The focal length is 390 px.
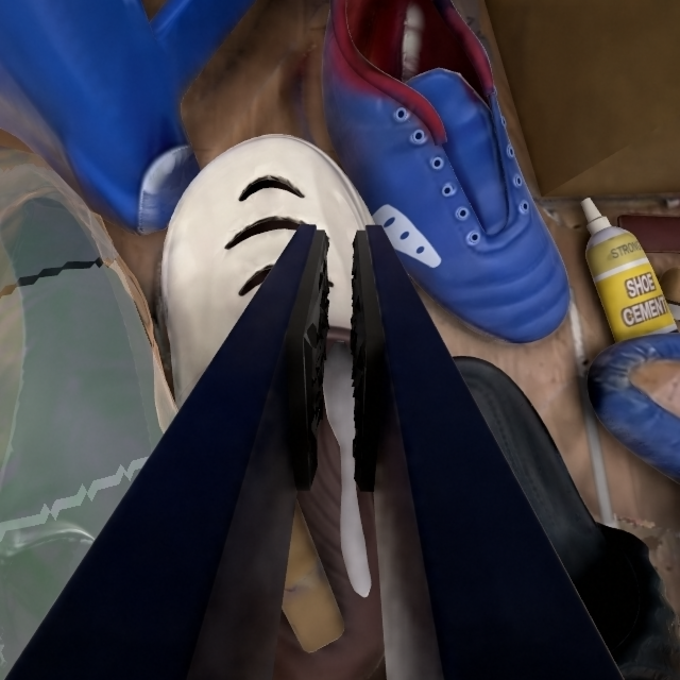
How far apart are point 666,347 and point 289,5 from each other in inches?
13.52

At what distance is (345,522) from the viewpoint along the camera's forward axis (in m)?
0.128

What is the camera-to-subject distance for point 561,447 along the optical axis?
230 mm

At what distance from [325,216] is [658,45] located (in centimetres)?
15.8

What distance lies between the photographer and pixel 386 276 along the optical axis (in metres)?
0.058

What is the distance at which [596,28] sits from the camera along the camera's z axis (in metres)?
0.196

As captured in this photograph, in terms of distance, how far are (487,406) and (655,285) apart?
5.28 inches

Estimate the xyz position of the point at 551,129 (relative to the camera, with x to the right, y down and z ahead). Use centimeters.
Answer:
(13.3, -13.2, 24.4)

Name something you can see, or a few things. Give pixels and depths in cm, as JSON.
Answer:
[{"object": "yellow glue tube", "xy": [618, 253], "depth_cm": 23.4}]

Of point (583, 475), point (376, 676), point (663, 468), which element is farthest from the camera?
point (583, 475)

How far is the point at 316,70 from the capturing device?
11.00 inches

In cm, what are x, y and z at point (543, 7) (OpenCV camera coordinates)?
(12.3, -20.1, 23.4)

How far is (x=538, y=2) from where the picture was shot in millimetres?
239

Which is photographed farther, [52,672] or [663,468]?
[663,468]

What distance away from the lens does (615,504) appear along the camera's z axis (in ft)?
0.737

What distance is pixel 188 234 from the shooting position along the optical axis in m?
0.183

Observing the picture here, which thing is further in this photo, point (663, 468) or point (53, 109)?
point (663, 468)

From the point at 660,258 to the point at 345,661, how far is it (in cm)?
30.4
